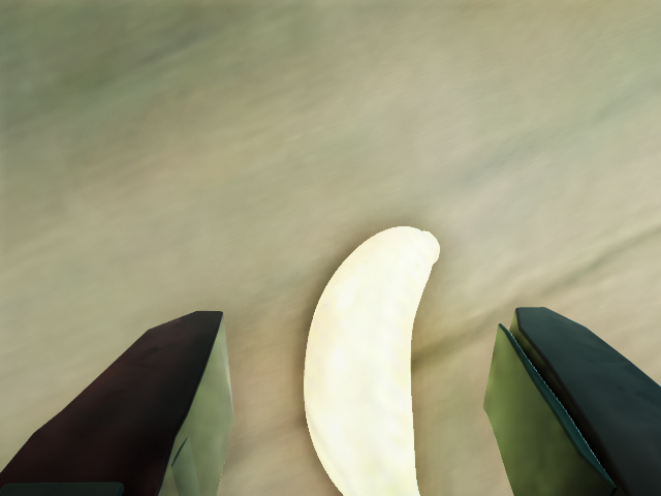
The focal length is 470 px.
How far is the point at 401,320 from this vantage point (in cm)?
10.0

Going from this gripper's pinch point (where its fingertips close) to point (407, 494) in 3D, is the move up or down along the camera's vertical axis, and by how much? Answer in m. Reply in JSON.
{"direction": "down", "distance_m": 0.033}

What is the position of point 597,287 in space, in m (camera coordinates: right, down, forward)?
(0.067, 0.010, 0.119)

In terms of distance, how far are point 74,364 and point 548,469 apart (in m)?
0.108

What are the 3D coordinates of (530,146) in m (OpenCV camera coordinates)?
(0.050, -0.026, 0.120)

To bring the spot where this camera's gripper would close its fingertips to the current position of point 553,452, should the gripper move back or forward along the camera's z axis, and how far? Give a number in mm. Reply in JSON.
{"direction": "back", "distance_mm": 28}

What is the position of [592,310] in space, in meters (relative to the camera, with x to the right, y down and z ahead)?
(0.066, 0.016, 0.119)

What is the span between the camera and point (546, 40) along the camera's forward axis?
4.72 inches

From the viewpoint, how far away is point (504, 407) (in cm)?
8.1

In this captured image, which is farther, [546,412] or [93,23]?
[93,23]

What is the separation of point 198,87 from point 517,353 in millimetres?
96

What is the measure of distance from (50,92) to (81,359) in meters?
0.067

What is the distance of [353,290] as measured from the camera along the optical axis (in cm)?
9.9

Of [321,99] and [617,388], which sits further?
[321,99]

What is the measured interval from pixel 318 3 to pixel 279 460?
115 millimetres

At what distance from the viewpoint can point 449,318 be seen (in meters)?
0.119

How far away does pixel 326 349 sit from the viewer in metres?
0.099

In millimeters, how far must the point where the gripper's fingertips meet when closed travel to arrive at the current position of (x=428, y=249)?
31

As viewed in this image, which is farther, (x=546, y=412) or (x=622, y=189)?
(x=622, y=189)

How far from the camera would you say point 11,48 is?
11.9 cm

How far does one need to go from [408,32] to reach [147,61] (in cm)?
6.6

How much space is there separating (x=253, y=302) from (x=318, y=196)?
31mm

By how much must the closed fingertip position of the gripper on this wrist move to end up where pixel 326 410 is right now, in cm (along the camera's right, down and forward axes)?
(-0.6, 1.3, 0.8)

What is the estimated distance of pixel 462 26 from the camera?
4.72 inches

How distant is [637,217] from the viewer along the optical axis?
12.0 cm
